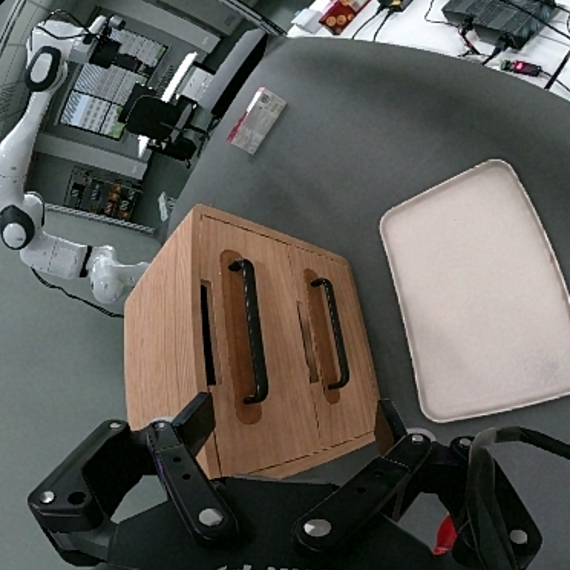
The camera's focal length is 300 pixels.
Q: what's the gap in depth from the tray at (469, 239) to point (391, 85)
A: about 164 mm
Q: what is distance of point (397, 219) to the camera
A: about 507 mm
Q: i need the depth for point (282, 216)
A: about 764 mm
